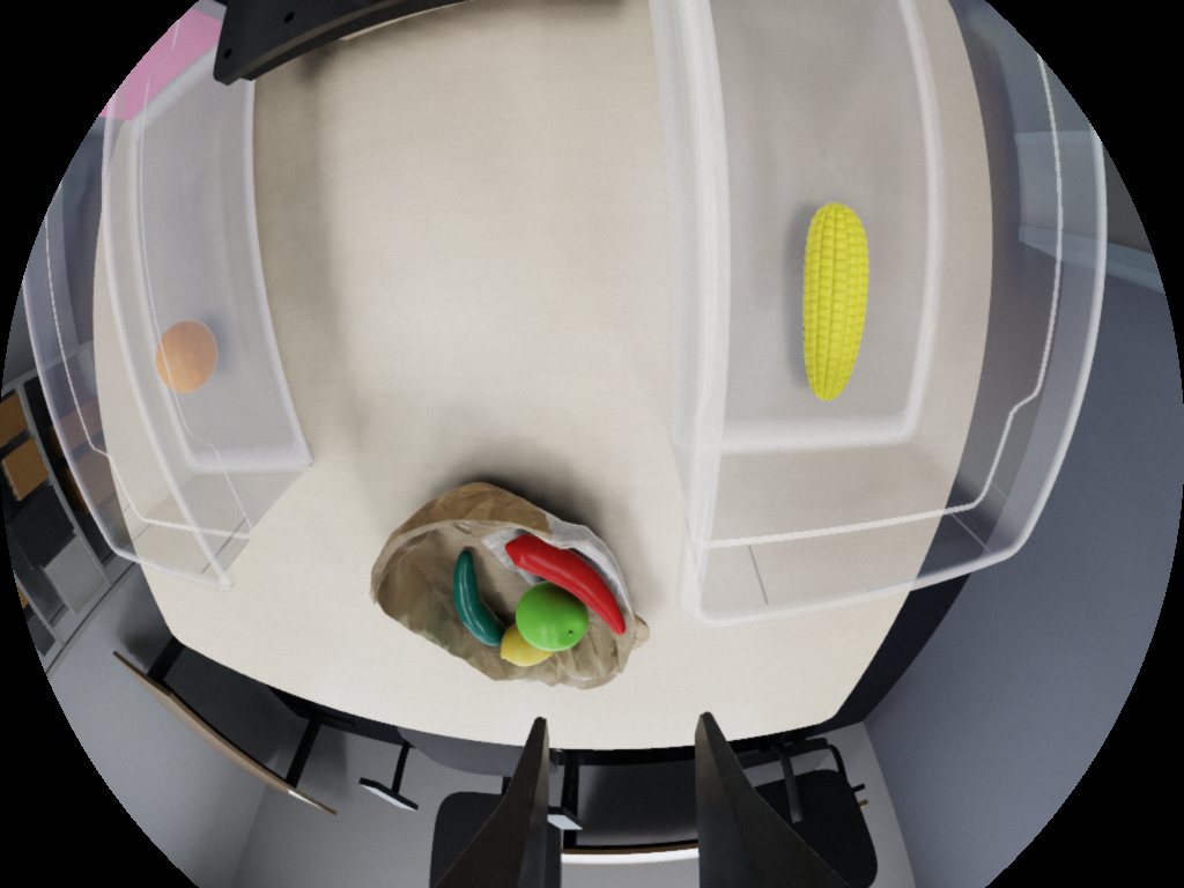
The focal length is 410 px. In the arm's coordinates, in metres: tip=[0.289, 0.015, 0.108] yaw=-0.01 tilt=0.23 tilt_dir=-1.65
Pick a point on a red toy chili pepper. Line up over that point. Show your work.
Red toy chili pepper: pixel (578, 572)
Going straight down, the gripper lands at: (612, 471)
Gap right in the picture ≈ -0.018 m
Gap up in the picture ≈ -0.053 m
Picture right, in the arm's axes = (cos(yaw), sin(yaw)) = (cos(-0.01), sin(-0.01)) = (1.000, -0.010)
Picture up, in the arm's axes = (-sin(yaw), cos(yaw)) = (0.010, 1.000)
Move = gap right × picture right + gap up × picture up = -0.018 × (1.000, -0.010) + (-0.053) × (0.010, 1.000) = (-0.019, -0.053) m
New position = tip + move = (0.289, 0.015) + (-0.019, -0.053) = (0.270, -0.038) m
Length of the move = √((-0.019)² + (-0.053)²) = 0.056 m
Lined up already (within 0.02 m)? 0.056 ≥ 0.02, so no
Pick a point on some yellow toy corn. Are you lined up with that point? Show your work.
Yellow toy corn: pixel (833, 260)
Going straight down, the gripper lands at: (612, 471)
Gap right in the picture ≈ 0.088 m
Gap up in the picture ≈ 0.118 m
Picture right, in the arm's axes = (cos(yaw), sin(yaw)) = (cos(-0.01), sin(-0.01)) = (1.000, -0.010)
Picture up, in the arm's axes = (-sin(yaw), cos(yaw)) = (0.010, 1.000)
Move = gap right × picture right + gap up × picture up = 0.088 × (1.000, -0.010) + 0.118 × (0.010, 1.000) = (0.089, 0.117) m
New position = tip + move = (0.289, 0.015) + (0.089, 0.117) = (0.378, 0.132) m
Length of the move = √(0.089² + 0.117²) = 0.147 m
Lined up (within 0.02 m)? 0.147 ≥ 0.02, so no
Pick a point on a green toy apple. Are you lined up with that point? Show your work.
Green toy apple: pixel (545, 615)
Going straight down, the gripper lands at: (612, 471)
Gap right in the picture ≈ -0.037 m
Gap up in the picture ≈ -0.072 m
Picture right, in the arm's axes = (cos(yaw), sin(yaw)) = (cos(-0.01), sin(-0.01)) = (1.000, -0.010)
Picture up, in the arm's axes = (-sin(yaw), cos(yaw)) = (0.010, 1.000)
Move = gap right × picture right + gap up × picture up = -0.037 × (1.000, -0.010) + (-0.072) × (0.010, 1.000) = (-0.038, -0.072) m
New position = tip + move = (0.289, 0.015) + (-0.038, -0.072) = (0.251, -0.057) m
Length of the move = √((-0.038)² + (-0.072)²) = 0.081 m
Lined up (within 0.02 m)? 0.081 ≥ 0.02, so no
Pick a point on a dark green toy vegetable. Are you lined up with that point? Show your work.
Dark green toy vegetable: pixel (487, 633)
Going straight down, the gripper lands at: (612, 471)
Gap right in the picture ≈ -0.081 m
Gap up in the picture ≈ -0.114 m
Picture right, in the arm's axes = (cos(yaw), sin(yaw)) = (cos(-0.01), sin(-0.01)) = (1.000, -0.010)
Picture up, in the arm's axes = (-sin(yaw), cos(yaw)) = (0.010, 1.000)
Move = gap right × picture right + gap up × picture up = -0.081 × (1.000, -0.010) + (-0.114) × (0.010, 1.000) = (-0.082, -0.113) m
New position = tip + move = (0.289, 0.015) + (-0.082, -0.113) = (0.207, -0.098) m
Length of the move = √((-0.082)² + (-0.113)²) = 0.140 m
Lined up (within 0.02 m)? 0.140 ≥ 0.02, so no
